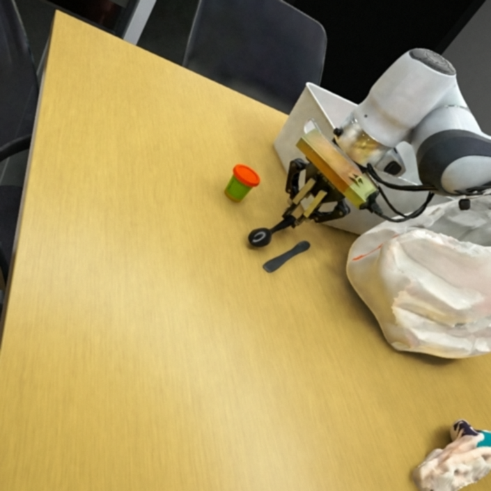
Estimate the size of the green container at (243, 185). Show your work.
Physical size ≈ 6.7 cm
Opposite edges: (226, 195), (252, 169)
Apparent size = √((252 - 226)² + (195 - 169)²) = 37 px
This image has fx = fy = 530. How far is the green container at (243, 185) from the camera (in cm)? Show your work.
Distance from the camera = focal length × physical size / apparent size = 530 × 6.7 / 37 = 96.0 cm
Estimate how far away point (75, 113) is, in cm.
87.0
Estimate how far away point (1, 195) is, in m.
1.06
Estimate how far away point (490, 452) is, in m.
0.69
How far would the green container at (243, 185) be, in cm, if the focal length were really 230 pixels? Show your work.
Distance from the camera = focal length × physical size / apparent size = 230 × 6.7 / 37 = 41.6 cm
